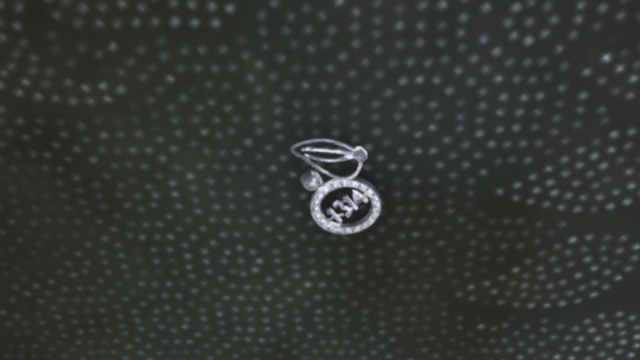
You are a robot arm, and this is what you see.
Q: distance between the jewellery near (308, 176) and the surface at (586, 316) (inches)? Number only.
2.7
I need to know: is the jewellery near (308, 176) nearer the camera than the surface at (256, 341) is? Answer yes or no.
yes
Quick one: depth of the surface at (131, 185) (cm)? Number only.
14.4
